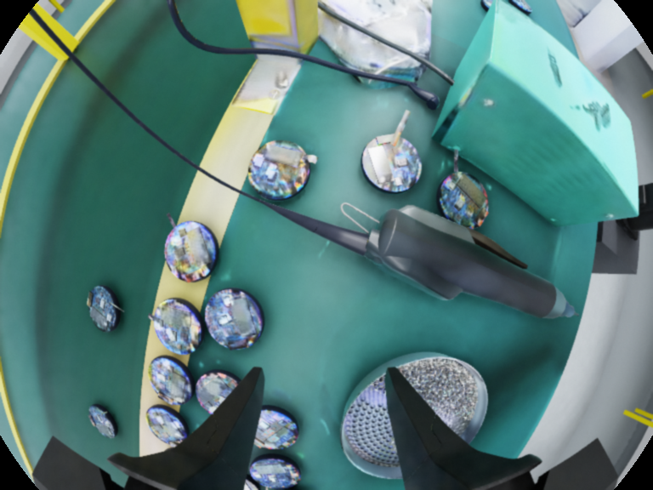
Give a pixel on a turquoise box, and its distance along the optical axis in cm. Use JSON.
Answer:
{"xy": [535, 139], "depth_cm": 11.4}

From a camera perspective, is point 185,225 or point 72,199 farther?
point 72,199

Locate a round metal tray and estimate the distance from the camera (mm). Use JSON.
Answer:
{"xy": [358, 424], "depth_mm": 166}

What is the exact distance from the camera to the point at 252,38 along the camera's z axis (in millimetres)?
164

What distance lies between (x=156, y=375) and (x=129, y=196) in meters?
0.163

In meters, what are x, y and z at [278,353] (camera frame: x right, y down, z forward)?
(-0.036, 0.080, 0.179)

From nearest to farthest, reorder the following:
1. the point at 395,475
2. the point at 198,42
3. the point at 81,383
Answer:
the point at 198,42, the point at 395,475, the point at 81,383

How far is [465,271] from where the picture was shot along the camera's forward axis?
14.7 centimetres

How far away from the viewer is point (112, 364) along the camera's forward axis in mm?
183

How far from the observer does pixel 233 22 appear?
8.04 inches

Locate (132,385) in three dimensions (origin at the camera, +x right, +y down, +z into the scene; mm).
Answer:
(-194, 141, 182)

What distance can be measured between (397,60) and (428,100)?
45 millimetres

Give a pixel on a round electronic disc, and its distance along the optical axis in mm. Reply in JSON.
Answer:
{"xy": [454, 199], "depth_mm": 174}

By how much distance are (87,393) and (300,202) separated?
0.341 metres

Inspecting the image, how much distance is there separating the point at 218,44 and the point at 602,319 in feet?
6.607

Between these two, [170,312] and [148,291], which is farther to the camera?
[148,291]

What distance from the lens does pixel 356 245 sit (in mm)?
155

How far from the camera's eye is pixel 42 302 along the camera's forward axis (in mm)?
187

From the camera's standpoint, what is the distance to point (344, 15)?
0.176m

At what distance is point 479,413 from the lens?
0.158 m
